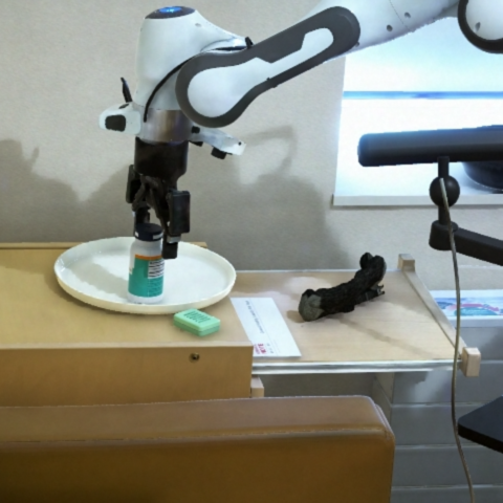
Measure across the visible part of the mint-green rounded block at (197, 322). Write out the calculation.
True span ~ 6.2 cm
Opposite edges: (176, 313), (216, 331)
Span in pixels = sqrt((216 - 176)**2 + (331 - 313)**2) = 44 px
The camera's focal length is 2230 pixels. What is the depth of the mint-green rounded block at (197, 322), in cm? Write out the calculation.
Distance = focal length * true span / span in pixels = 2230 * 6.2 / 44 = 314.2 cm
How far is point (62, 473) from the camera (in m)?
2.876
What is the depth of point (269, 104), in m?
3.461
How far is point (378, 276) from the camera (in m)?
3.274
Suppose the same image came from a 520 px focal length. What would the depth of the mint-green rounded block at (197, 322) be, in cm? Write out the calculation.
Distance = focal length * true span / span in pixels = 520 * 6.2 / 44 = 73.3 cm
